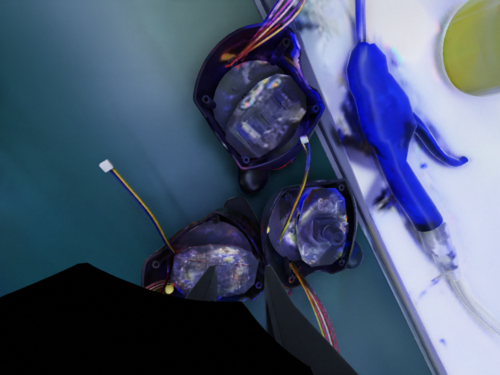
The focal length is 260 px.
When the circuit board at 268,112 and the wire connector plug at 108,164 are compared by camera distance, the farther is the circuit board.
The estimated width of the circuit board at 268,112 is 41 millimeters.
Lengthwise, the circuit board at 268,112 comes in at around 64 millimeters.
